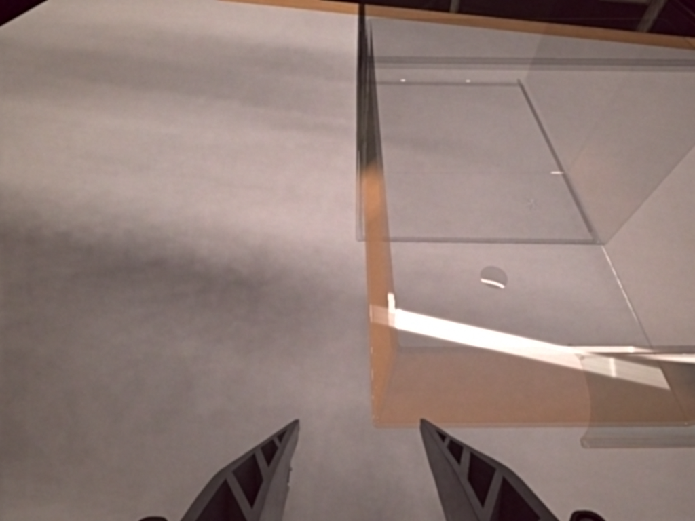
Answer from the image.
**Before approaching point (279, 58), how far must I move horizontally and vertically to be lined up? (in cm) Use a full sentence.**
Pointing the fingers straight at point (279, 58) calls for a shift of 7.2 centimetres to the left and 20.6 centimetres up.

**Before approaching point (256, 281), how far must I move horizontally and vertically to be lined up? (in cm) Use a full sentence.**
Pointing the fingers straight at point (256, 281) calls for a shift of 5.7 centimetres to the left and 3.1 centimetres up.

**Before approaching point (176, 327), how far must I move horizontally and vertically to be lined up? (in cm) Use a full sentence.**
Pointing the fingers straight at point (176, 327) calls for a shift of 9.5 centimetres to the left and 1.2 centimetres up.

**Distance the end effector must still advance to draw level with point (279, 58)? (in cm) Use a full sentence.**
To be level with point (279, 58), the gripper must still advance 28.2 centimetres.

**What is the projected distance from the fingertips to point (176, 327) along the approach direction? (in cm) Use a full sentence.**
Projected onto the approach axis, the distance from the fingertips to point (176, 327) comes to 6.4 centimetres.

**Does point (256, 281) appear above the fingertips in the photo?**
Yes.

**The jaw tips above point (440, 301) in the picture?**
No.

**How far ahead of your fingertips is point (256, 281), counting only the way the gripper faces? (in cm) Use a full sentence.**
In the pointing direction, the distance still to close between the jaws and point (256, 281) is 8.6 centimetres.

